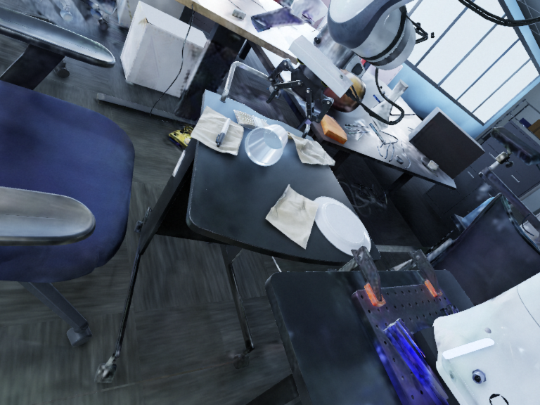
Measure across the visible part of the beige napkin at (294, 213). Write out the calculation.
Real span ≈ 9.9 cm
Edges: (276, 202), (312, 225)
Span in the image = √((312 − 276)² + (225 − 202)²) = 43 px
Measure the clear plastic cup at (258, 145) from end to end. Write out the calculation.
Real span ≈ 9.6 cm
Edges: (244, 145), (285, 145)
Span in the image = 285 − 244 = 41 px
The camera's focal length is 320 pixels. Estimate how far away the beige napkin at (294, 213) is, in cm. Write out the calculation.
Depth = focal length × real span / span in the image = 320 × 9.9 / 43 = 73.7 cm
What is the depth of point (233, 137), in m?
0.776
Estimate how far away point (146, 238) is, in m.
1.062
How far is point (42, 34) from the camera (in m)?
0.772
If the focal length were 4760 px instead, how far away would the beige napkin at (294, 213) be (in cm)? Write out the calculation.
Depth = focal length × real span / span in the image = 4760 × 9.9 / 43 = 1095.9 cm
